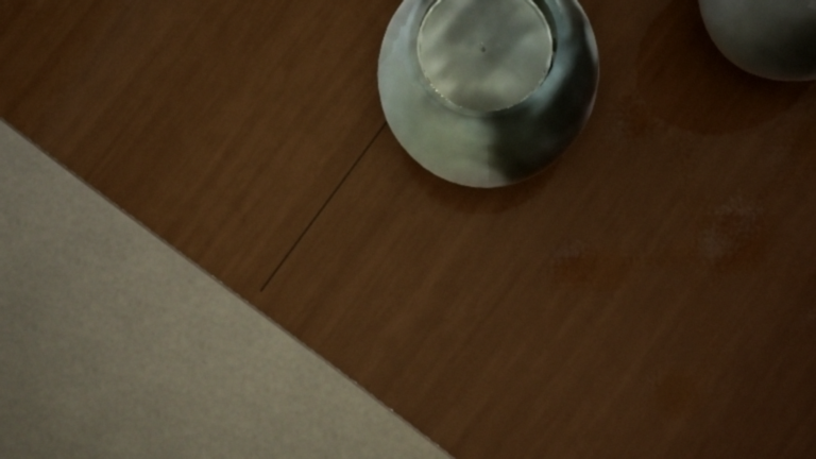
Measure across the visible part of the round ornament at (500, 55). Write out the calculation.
Actual size ≈ 3.6 cm
Edges: (417, 55), (551, 55)
Apparent size = 551 − 417 = 134 px
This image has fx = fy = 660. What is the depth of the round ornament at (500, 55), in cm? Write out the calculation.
Depth = focal length × actual size / apparent size = 660 × 3.6 / 134 = 17.7 cm
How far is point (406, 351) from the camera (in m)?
0.228
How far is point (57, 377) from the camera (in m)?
1.072
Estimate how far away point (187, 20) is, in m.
0.249
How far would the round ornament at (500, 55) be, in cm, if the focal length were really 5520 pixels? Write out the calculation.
Depth = focal length × actual size / apparent size = 5520 × 3.6 / 134 = 148.3 cm
